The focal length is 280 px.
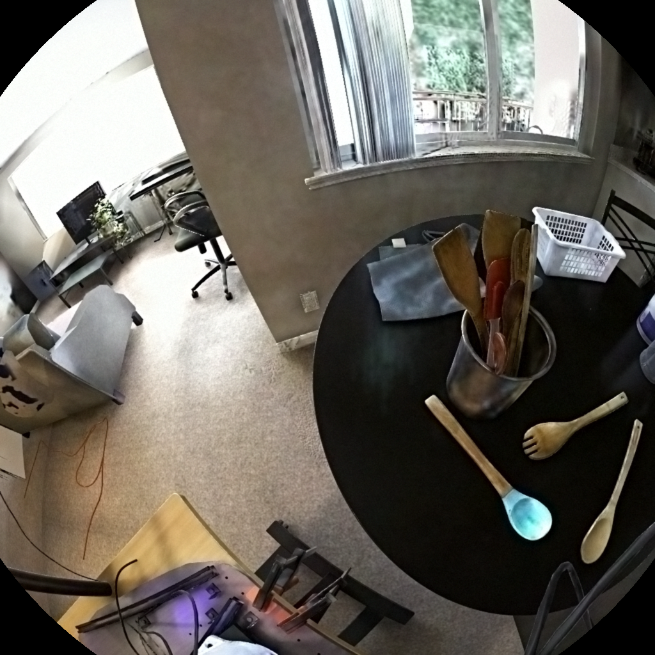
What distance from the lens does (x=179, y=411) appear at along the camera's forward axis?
54.10 inches

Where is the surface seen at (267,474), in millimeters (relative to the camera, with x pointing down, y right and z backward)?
(657, -271, -1097)

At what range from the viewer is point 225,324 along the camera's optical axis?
5.729 ft

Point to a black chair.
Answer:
[611, 196]

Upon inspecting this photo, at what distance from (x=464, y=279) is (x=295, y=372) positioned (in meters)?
1.19

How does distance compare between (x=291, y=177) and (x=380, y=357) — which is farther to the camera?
(x=291, y=177)

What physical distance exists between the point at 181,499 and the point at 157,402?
4.235 ft

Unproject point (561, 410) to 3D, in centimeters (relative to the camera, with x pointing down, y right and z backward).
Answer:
(15.2, 42.8, -36.2)

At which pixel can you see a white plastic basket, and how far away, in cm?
(559,264), 52.5 cm

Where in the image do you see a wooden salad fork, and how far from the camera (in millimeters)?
(542, 433), 341 millimeters

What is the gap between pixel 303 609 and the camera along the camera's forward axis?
0.910ft

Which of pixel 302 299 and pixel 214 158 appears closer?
pixel 214 158

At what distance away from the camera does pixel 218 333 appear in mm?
1706

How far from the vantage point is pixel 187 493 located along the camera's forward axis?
106.2 centimetres

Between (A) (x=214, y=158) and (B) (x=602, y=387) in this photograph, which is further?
(A) (x=214, y=158)

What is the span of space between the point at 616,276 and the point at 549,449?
0.67 m

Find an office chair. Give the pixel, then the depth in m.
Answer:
(192, 228), 1.434 m

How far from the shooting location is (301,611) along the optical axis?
0.902 feet

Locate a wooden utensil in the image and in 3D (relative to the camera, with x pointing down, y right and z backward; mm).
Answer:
[449, 251], at (-92, 147, -301)

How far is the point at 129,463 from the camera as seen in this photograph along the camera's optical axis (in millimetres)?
1186

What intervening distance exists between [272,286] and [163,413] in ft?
3.36

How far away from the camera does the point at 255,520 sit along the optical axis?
0.96 meters

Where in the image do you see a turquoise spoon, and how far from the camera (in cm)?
(520, 516), 27.5 cm
